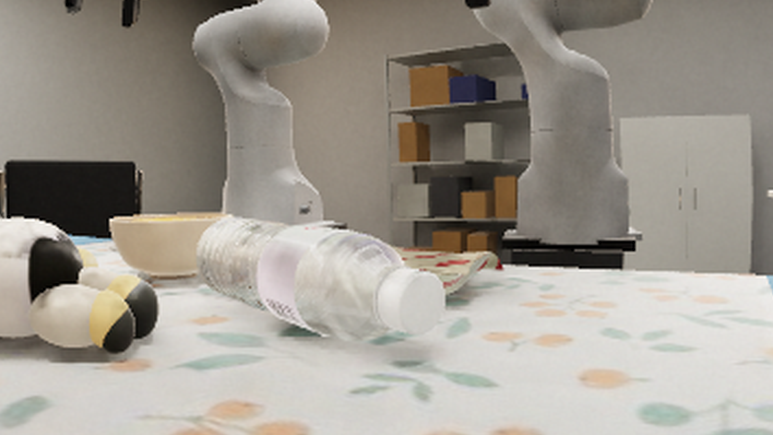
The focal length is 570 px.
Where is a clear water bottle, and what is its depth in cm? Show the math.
Pixel: (293, 259)
Endpoints: (284, 318), (309, 225)
Size in pixels = sqrt((309 - 284)^2 + (318 - 225)^2) = 96 px
True size ≈ 5.5 cm
Distance from the camera = focal length * true size / size in pixels = 570 * 5.5 / 96 = 32.7 cm
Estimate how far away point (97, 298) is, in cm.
26.2
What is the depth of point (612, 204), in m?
0.635
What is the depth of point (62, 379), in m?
0.229
